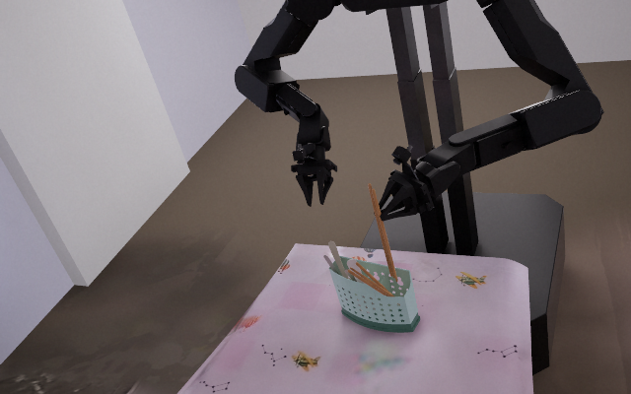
Q: i need the depth for point (437, 65)
Measure in meters. A rough figure will do. Tell me briefly.
A: Close to 1.7 m.
Q: Is it more than 1 m from the camera to point (457, 243)? Reply YES or NO.
A: YES
Q: What's the range from the camera to point (291, 41) (meters)? A rough figure will do. Tell me briefly.
A: About 1.7 m.
Q: how far away is point (417, 85) from the camera in this shot
Measure in meters. A rough figure will do. Answer in a sentence.
A: I'd estimate 1.7 m.
Q: How far does point (496, 159) lie from the point of view of this shot (meters)? A rough figure will do. Answer in a sentence.
A: Its depth is about 1.4 m.
Q: Tell me the distance between the camera and point (319, 118). Measure in meters. A rough figure will do. Tell me briefly.
A: Somewhere near 1.7 m.
